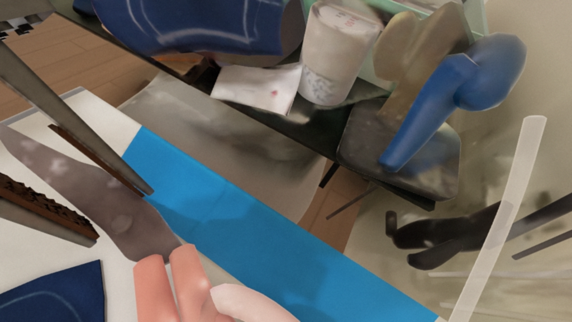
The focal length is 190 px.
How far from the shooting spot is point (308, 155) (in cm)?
42.7

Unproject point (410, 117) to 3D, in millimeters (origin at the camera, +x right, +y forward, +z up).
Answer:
(98, 150, 34)

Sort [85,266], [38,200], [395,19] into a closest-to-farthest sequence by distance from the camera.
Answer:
[38,200] < [85,266] < [395,19]

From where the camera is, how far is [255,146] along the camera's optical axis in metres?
0.332

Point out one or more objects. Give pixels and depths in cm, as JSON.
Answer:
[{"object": "white sheet", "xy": [272, 88], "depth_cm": 22.0}]

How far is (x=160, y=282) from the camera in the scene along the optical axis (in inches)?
3.43

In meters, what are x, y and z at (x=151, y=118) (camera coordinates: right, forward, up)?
(-0.205, 0.292, 0.065)

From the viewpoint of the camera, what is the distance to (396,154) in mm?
167

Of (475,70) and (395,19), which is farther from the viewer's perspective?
(395,19)

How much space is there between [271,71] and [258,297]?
216mm

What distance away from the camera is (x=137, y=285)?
0.280 ft

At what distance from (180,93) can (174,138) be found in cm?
8.8

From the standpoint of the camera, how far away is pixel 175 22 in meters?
0.185

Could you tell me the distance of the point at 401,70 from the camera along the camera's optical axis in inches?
7.23

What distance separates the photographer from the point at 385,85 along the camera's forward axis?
0.277 m

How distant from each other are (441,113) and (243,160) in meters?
0.258

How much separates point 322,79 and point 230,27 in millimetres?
106

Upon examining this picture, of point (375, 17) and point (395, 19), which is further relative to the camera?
point (375, 17)
